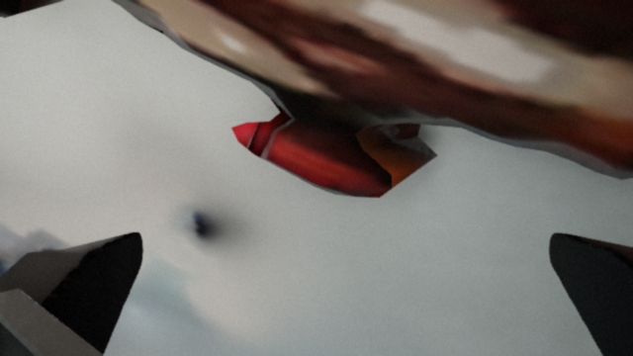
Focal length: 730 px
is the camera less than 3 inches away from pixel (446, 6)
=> No
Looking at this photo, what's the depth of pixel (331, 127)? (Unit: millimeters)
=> 251
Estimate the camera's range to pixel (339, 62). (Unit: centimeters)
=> 22.1
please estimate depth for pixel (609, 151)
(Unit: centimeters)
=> 24.4
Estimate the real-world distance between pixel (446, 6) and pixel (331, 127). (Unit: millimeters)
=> 65
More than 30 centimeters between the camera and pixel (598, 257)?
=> No
